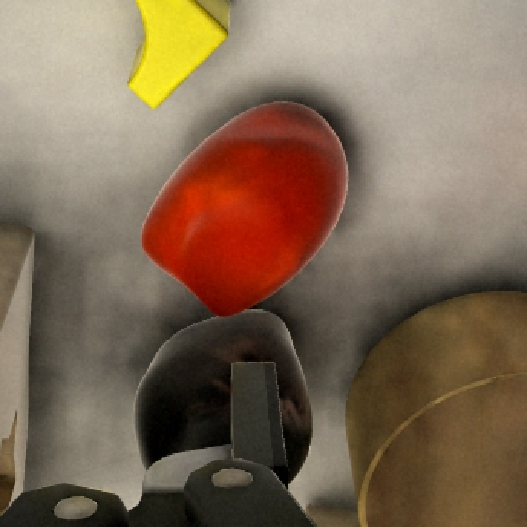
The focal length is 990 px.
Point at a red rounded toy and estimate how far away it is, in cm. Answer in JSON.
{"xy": [279, 204], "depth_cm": 26.5}
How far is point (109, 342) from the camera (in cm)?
33.5
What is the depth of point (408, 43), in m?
0.290
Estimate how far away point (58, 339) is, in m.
0.334
